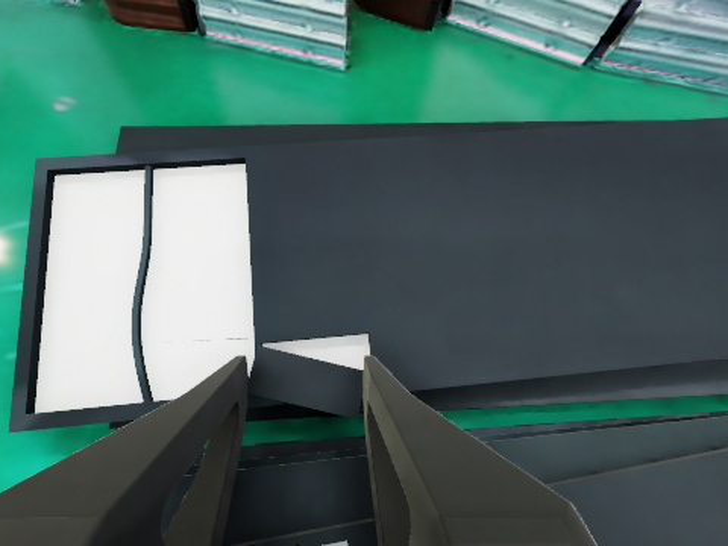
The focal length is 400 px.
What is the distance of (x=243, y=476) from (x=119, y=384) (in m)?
0.052

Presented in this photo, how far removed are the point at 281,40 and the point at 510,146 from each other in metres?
0.129

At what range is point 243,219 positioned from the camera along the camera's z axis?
144 millimetres

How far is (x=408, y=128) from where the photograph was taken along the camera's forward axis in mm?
178

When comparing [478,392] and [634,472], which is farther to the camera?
[478,392]

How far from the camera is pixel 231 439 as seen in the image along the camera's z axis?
0.107m

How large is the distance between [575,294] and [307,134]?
12.2cm

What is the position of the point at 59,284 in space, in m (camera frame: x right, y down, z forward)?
(-0.106, 0.004, 0.129)

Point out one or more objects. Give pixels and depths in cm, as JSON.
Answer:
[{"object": "dark grey slab", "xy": [298, 378], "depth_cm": 12.6}, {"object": "dark sheet", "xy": [662, 439], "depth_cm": 13.3}]

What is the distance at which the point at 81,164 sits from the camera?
0.446ft

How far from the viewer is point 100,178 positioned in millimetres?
140

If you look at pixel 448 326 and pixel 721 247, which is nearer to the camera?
pixel 448 326

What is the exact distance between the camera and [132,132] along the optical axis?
0.160m

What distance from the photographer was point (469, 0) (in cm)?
22.2

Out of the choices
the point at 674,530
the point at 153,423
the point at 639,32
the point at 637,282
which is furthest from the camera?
the point at 639,32

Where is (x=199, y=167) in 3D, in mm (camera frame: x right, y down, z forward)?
(-64, -41, 147)

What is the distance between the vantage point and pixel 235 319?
0.441ft
